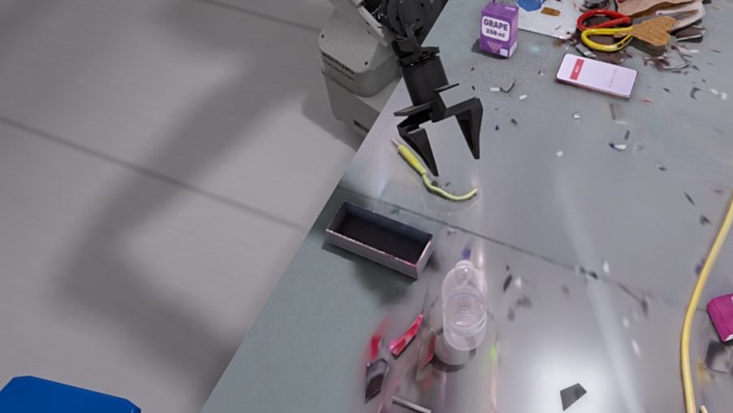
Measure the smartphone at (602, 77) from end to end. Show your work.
Actual size ≈ 15.4 cm
Opposite edges: (557, 66), (634, 85)
Size in pixels = √((634 − 557)² + (85 − 66)²) = 79 px
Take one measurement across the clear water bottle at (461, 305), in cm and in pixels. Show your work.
Actual size ≈ 6.1 cm
Opposite edges: (442, 305), (486, 305)
Size in pixels = 486 − 442 = 44 px
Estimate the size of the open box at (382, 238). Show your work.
Actual size ≈ 17.7 cm
Opposite edges: (332, 219), (428, 257)
Size in pixels = √((428 − 332)² + (257 − 219)²) = 103 px
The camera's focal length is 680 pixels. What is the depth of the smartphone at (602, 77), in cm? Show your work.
Depth = focal length × actual size / size in pixels = 680 × 15.4 / 79 = 132.6 cm
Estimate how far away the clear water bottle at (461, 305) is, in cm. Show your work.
Depth = focal length × actual size / size in pixels = 680 × 6.1 / 44 = 94.3 cm
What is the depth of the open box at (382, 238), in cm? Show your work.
Depth = focal length × actual size / size in pixels = 680 × 17.7 / 103 = 116.9 cm
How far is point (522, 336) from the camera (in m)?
1.05
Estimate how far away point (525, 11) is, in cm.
147.6
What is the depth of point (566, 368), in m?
1.01
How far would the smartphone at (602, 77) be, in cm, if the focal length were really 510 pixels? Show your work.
Depth = focal length × actual size / size in pixels = 510 × 15.4 / 79 = 99.4 cm
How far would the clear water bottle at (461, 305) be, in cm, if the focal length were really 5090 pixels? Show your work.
Depth = focal length × actual size / size in pixels = 5090 × 6.1 / 44 = 705.7 cm
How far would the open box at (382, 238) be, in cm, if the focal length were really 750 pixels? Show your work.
Depth = focal length × actual size / size in pixels = 750 × 17.7 / 103 = 128.9 cm
